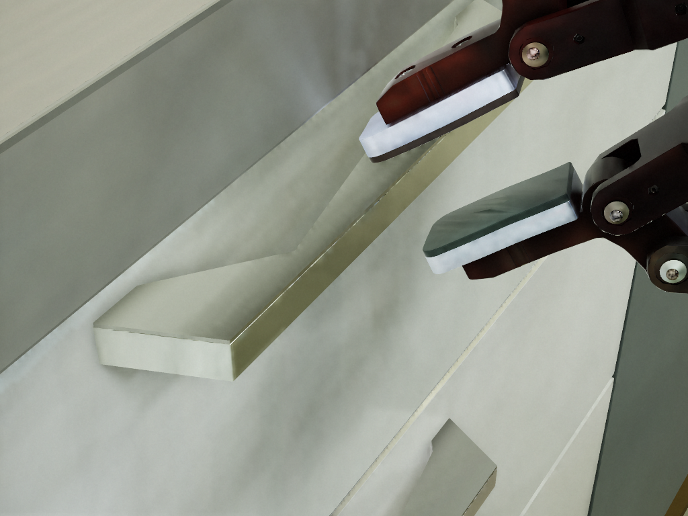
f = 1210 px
What's the spatial distance between the surface at (x=359, y=469) and the surface at (x=248, y=409)? [centimetres] Use a full sentence.
The surface at (x=359, y=469) and the surface at (x=248, y=409) are 9.9 cm apart.
What's the spatial distance between the surface at (x=411, y=95) and the surface at (x=91, y=214)? [centimetres] Use a full sentence.
The surface at (x=411, y=95) and the surface at (x=91, y=214) are 9.0 cm apart.
What's the spatial distance between the surface at (x=584, y=479) and the surface at (x=347, y=414)? [centimetres] Use a full sentence.
The surface at (x=584, y=479) and the surface at (x=347, y=414) are 40.8 cm apart.
Depth difference? the surface at (x=359, y=469) vs. the surface at (x=248, y=409). [centimetres] Use a full sentence.
The extra depth of the surface at (x=359, y=469) over the surface at (x=248, y=409) is 8.9 cm.
